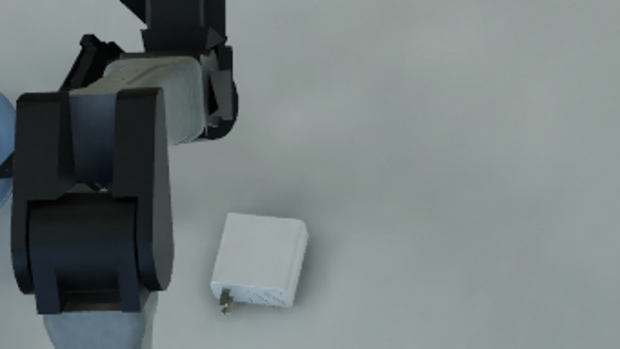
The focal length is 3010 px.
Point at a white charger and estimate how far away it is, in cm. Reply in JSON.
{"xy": [273, 269], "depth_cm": 220.7}
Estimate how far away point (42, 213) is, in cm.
185.0
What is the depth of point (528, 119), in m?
2.252
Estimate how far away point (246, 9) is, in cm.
235.7
